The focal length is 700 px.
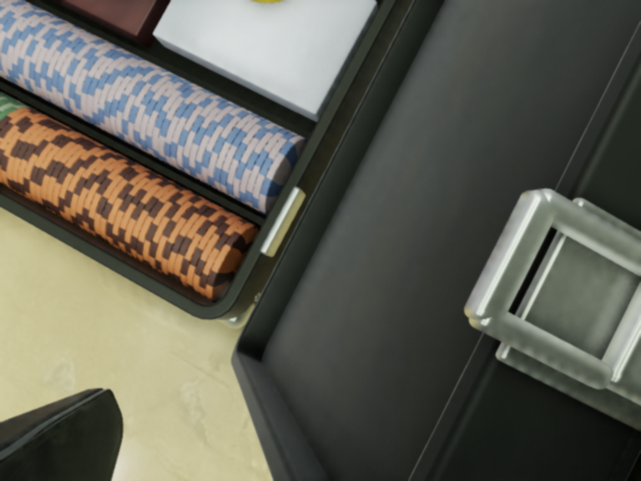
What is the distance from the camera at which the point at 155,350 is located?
34.1 centimetres

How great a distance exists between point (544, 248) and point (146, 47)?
0.289 m

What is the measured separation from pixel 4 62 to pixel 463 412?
0.308 meters

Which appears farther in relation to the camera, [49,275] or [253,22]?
[49,275]

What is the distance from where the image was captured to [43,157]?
0.315m

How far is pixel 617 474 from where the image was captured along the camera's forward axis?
3.85 inches

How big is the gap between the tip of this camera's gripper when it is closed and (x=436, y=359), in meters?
0.020

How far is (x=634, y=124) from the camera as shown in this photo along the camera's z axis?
0.095 metres

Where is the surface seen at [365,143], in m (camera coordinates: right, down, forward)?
(0.019, -0.041, 0.297)

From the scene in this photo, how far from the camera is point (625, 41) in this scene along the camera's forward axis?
0.417ft

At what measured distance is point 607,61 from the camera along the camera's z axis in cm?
13.0

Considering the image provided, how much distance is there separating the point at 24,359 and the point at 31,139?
0.111m

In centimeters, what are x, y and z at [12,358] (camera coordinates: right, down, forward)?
(-15.4, 5.9, 35.2)

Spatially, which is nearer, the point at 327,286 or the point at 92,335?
the point at 327,286

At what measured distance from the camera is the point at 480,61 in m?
0.206

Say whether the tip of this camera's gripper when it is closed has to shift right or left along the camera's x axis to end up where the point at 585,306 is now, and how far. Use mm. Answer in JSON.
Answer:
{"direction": "right", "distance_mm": 32}

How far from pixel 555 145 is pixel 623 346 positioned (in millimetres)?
53

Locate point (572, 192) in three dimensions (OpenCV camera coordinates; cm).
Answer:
(3.4, -0.6, 9.4)

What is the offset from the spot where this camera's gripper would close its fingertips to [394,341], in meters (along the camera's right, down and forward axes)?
(0.014, -0.003, 0.031)

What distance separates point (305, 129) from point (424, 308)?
188 mm

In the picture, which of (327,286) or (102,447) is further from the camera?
(327,286)

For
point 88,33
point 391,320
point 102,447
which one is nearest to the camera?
point 102,447

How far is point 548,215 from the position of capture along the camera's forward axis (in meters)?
0.086

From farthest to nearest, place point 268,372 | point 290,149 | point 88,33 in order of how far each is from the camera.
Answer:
point 88,33, point 290,149, point 268,372

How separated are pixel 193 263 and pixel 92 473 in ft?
0.585

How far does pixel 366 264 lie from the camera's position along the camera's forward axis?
21.3cm

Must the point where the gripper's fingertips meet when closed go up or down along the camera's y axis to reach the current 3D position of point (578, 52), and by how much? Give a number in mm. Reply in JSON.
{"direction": "up", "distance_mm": 65}
